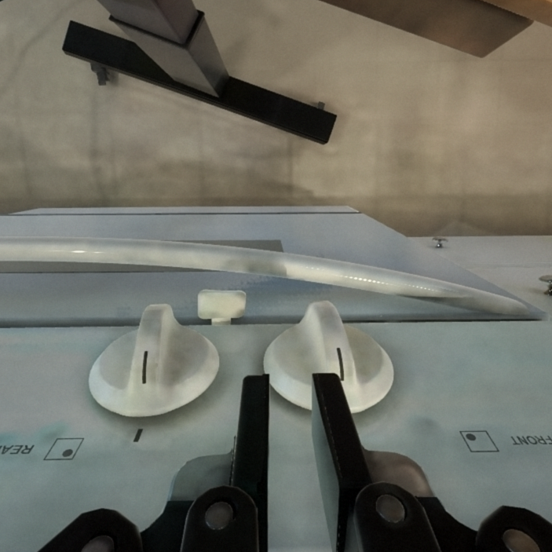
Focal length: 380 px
Question: Report the depth value at the stove knob located at (165, 382). Roughly is fine.
Answer: Approximately 15 cm.

Question: I'm checking: the spot at (443, 63) further than 200 cm from the camera? True or false?
Answer: False.

Question: Based on this photo, what's the distance between the stove knob located at (165, 382) and the spot at (294, 480)? Roughly is fine.
Answer: Approximately 6 cm.

Question: Estimate how far from the lens the spot at (386, 117) is. Roughly is fine.
Answer: Approximately 93 cm.

Question: The spot at (102, 428) and the spot at (294, 312): how much farther off is the second one? Roughly is fine.
Answer: Approximately 11 cm.

Question: the depth at the spot at (294, 480)? Roughly is fine.
Answer: Approximately 13 cm.

Question: What is the distance between the camera and the spot at (213, 111)? Roughly is fine.
Answer: Approximately 92 cm.

